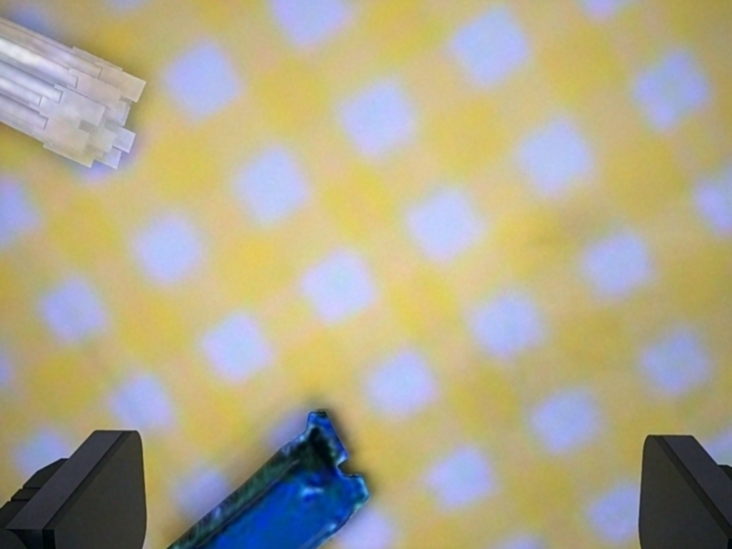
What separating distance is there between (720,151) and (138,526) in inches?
11.76

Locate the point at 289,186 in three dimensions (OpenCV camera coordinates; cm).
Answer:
(-3.3, -3.8, 36.8)

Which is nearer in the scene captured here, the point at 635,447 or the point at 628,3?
the point at 628,3

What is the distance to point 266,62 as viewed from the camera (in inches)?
14.04

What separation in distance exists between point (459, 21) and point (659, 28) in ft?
0.267

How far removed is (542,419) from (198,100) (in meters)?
0.207

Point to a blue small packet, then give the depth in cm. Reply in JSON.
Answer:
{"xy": [301, 512], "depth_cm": 37.9}

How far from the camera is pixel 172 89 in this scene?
0.361m

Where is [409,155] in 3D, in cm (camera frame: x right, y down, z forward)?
(1.9, -5.1, 36.3)

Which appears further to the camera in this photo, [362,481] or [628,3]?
[362,481]

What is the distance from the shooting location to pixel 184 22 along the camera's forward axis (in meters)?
0.354

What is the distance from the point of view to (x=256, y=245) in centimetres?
37.4

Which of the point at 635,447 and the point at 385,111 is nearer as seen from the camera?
the point at 385,111

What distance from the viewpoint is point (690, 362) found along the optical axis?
0.378m

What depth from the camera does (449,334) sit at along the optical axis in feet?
1.245

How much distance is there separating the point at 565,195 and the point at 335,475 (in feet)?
0.527

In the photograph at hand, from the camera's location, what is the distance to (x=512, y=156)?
0.362m

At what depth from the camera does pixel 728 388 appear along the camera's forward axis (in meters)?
0.380
